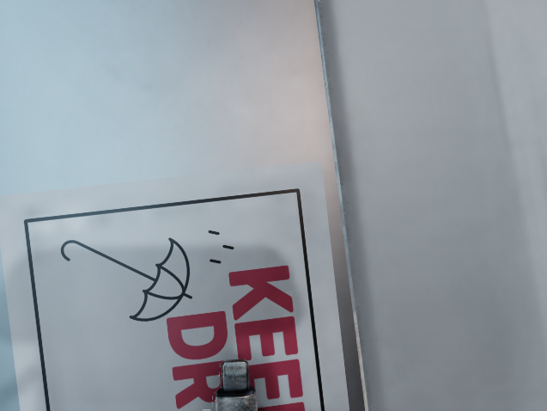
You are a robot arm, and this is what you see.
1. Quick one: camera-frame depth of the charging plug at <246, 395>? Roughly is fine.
9cm
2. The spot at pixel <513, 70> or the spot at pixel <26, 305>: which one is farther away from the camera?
The spot at pixel <513, 70>
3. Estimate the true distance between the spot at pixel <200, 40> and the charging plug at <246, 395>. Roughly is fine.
9cm
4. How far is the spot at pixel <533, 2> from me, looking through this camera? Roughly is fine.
13cm
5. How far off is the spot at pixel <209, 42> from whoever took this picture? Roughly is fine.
11cm
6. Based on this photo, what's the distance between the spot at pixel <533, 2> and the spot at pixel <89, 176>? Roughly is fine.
16cm
